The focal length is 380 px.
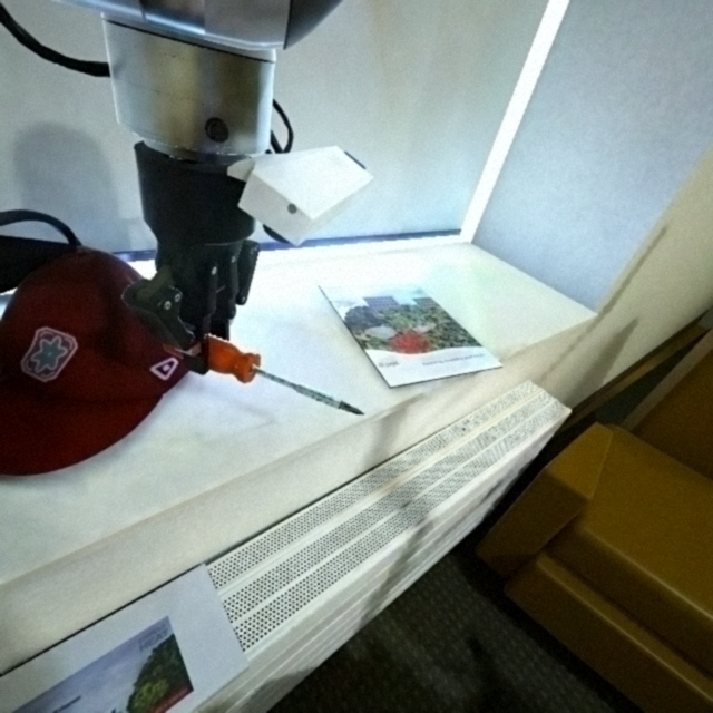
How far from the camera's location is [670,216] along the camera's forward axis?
79.0 cm

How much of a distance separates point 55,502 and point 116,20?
0.344 metres

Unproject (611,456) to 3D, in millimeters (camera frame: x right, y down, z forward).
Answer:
(692, 271, 1023)

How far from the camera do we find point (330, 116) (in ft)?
2.035

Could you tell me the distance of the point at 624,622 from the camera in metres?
0.827

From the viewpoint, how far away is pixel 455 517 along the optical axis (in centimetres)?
69.0

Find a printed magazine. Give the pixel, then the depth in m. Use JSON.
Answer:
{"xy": [391, 329], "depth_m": 0.630}

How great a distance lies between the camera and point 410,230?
0.900 metres

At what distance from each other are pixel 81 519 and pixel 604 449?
103.2 cm

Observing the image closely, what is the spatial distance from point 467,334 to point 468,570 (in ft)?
2.786

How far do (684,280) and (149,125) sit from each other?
1841 mm

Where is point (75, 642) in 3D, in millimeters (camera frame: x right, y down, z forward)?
(-282, 286, 377)

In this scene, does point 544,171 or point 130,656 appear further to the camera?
point 544,171

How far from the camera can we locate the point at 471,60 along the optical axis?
717 millimetres

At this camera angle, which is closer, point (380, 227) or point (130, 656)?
point (130, 656)

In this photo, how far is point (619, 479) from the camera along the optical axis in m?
0.961

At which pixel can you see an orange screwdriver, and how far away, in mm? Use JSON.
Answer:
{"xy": [228, 363], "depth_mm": 325}

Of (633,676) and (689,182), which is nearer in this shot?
(689,182)

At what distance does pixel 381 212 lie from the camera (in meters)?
0.812
